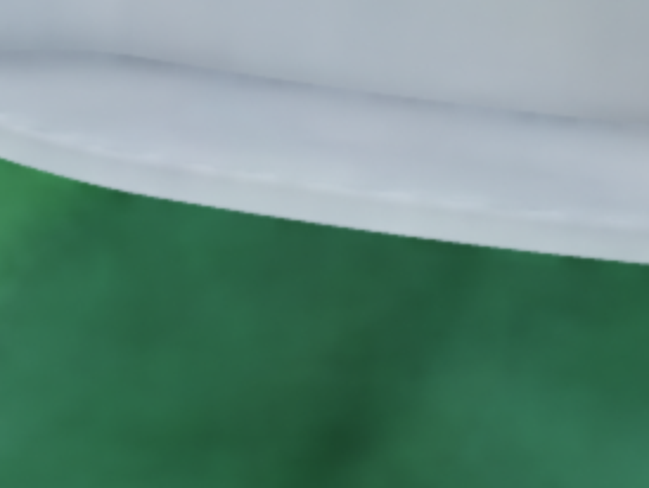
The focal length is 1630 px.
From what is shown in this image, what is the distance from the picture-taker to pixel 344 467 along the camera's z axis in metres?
0.213

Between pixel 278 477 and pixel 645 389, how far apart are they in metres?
0.052

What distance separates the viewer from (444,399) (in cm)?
22.1

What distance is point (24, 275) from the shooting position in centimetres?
23.6

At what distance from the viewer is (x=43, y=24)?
5.76 inches

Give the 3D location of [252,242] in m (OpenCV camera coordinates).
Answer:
(-0.011, 0.000, 0.241)

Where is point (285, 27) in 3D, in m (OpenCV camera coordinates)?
(-0.003, -0.019, 0.141)

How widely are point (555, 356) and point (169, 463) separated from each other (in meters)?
0.055

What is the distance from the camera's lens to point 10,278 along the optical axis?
0.771 feet

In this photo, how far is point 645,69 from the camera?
137mm

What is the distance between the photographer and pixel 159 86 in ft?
0.477

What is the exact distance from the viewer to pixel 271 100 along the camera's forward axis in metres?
0.144

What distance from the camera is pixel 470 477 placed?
21.2cm

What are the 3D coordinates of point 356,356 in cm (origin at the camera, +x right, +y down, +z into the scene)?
(0.4, 1.5, 22.6)
